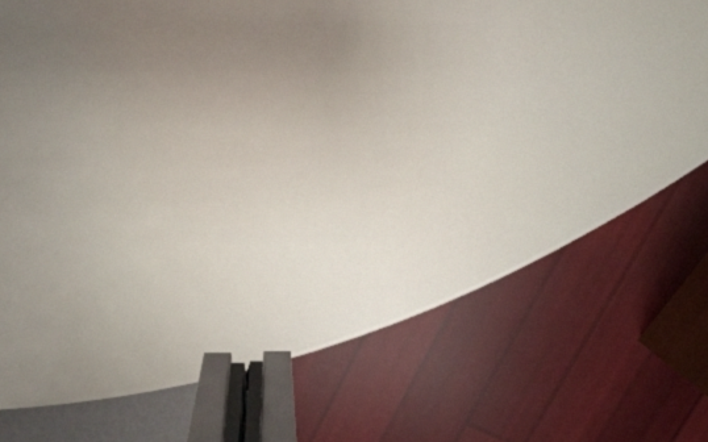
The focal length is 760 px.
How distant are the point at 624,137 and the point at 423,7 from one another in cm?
6.8

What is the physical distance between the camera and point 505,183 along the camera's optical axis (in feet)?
0.730

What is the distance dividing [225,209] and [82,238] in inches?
1.70

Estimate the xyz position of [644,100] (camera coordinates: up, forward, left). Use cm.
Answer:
(3.3, 22.1, -8.1)

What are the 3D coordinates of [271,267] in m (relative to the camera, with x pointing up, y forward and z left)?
(-0.014, 0.223, 0.024)

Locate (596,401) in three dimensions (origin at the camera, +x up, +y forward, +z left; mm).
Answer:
(-252, 1071, -336)

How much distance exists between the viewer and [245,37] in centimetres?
21.0

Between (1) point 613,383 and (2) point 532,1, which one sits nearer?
(2) point 532,1

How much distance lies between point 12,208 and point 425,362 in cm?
87.6

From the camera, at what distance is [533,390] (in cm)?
106.2

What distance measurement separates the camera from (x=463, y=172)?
22.1 cm

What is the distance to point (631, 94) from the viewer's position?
220 millimetres

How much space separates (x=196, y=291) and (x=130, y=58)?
0.069 meters

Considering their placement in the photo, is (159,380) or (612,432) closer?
(159,380)

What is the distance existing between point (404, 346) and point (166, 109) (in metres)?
0.859

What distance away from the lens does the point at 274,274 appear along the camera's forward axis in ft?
0.733

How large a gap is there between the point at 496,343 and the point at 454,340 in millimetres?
58

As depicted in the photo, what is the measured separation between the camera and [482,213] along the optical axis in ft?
0.734

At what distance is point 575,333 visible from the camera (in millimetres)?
1050

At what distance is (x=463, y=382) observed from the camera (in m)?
1.053
